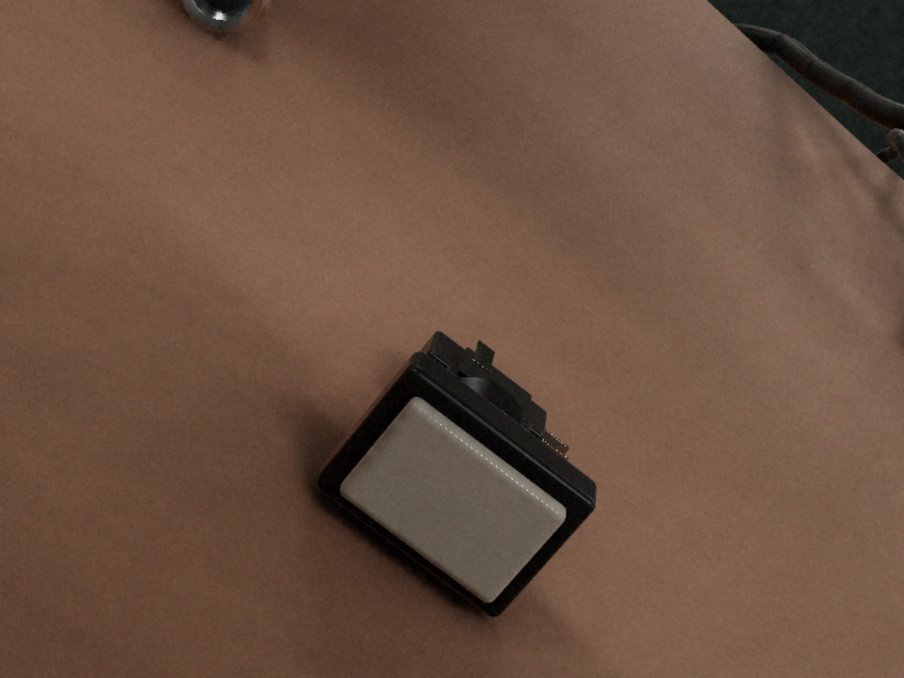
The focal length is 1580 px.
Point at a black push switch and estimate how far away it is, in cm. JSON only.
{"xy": [428, 432], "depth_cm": 30.7}
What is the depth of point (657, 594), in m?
0.369
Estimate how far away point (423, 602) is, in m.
0.315
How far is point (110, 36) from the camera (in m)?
0.408
